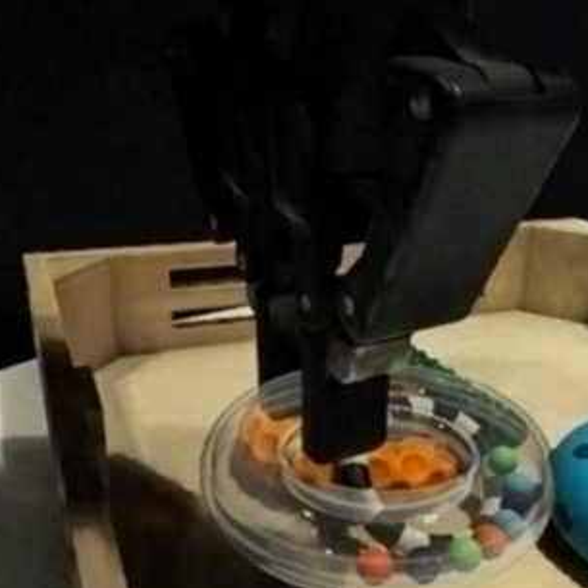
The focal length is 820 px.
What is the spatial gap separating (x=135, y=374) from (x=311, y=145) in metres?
0.23

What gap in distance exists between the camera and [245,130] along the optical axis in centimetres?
19.2

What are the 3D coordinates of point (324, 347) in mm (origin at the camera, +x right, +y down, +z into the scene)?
(7, 13, 190)

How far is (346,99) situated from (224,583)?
0.15m

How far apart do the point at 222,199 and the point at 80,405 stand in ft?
0.24

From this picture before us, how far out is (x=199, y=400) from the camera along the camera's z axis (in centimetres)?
35.5

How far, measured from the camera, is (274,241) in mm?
212

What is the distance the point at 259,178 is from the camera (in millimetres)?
199

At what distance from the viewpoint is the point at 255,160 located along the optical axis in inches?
7.73

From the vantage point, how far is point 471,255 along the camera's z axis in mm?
155

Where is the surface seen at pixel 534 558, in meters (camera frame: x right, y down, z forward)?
(0.078, 0.085, 0.252)

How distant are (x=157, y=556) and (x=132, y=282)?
0.525ft

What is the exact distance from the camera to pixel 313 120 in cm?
16.7

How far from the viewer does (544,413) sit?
0.35m

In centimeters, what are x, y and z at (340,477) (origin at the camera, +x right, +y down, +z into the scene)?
(1.5, 5.9, 25.6)

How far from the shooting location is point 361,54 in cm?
15.3
